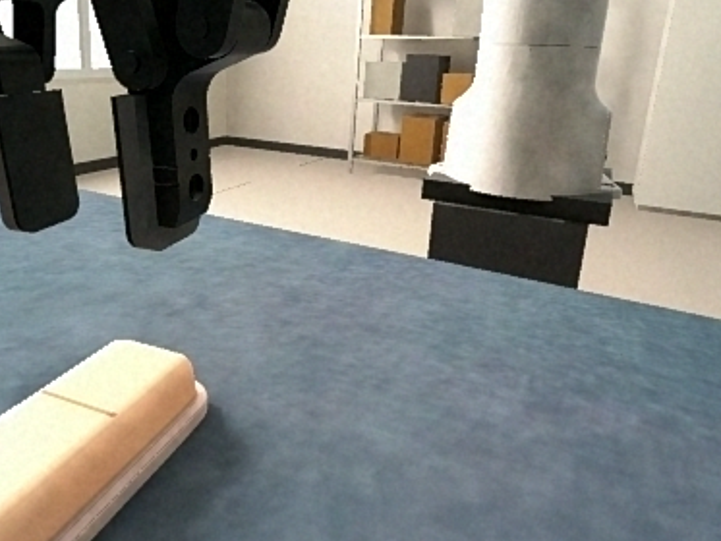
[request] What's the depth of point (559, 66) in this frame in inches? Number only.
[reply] 20.9
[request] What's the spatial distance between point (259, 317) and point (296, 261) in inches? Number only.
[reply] 3.6
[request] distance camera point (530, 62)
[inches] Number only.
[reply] 20.9
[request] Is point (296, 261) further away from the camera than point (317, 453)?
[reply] Yes
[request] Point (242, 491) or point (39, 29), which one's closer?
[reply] point (39, 29)
